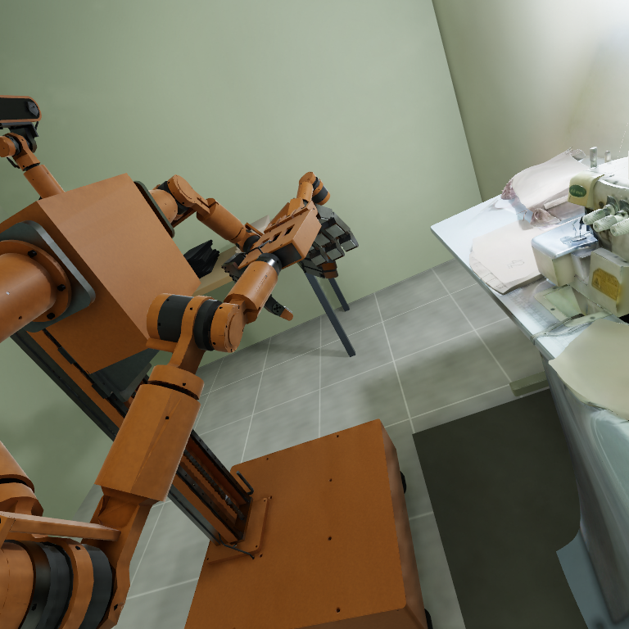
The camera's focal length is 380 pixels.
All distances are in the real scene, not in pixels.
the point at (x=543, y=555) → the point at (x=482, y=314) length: 126 cm
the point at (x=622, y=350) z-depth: 58 cm
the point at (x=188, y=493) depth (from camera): 103 cm
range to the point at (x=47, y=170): 72 cm
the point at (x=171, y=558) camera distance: 168 cm
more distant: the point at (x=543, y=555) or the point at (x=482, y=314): The point at (x=482, y=314)
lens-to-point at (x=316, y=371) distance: 238 cm
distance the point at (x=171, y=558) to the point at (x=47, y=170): 165 cm
